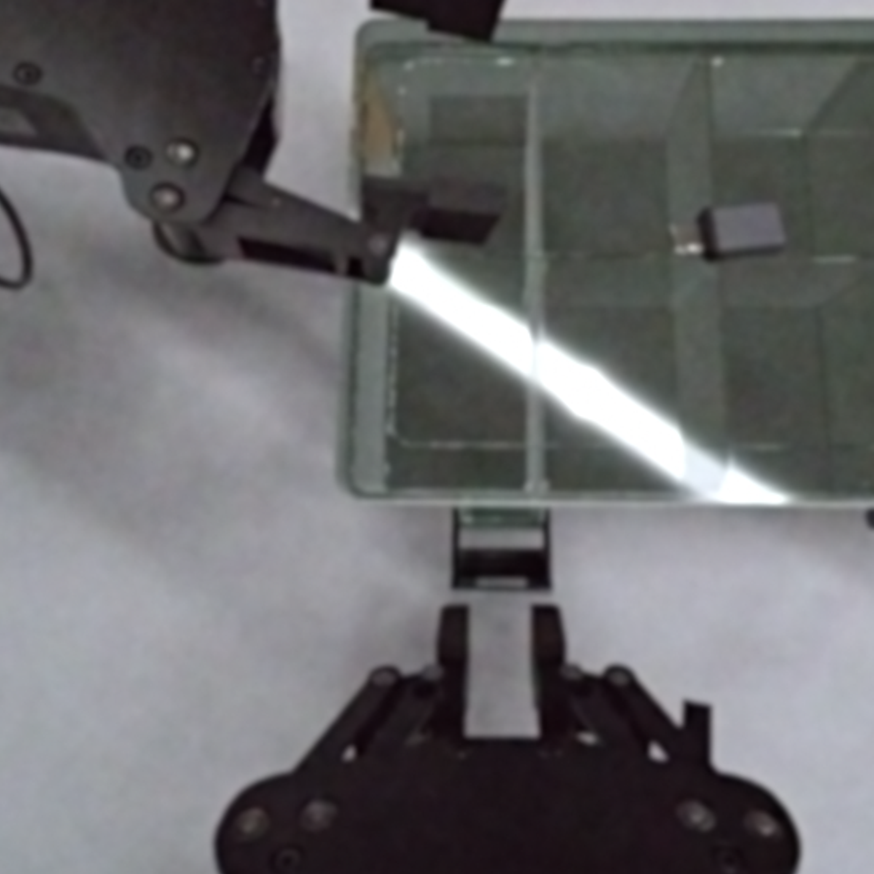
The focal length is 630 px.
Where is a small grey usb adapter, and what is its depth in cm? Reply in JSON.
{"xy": [713, 240], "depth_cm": 15.2}
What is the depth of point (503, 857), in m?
0.09
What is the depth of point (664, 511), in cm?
19.9
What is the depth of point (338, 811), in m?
0.10
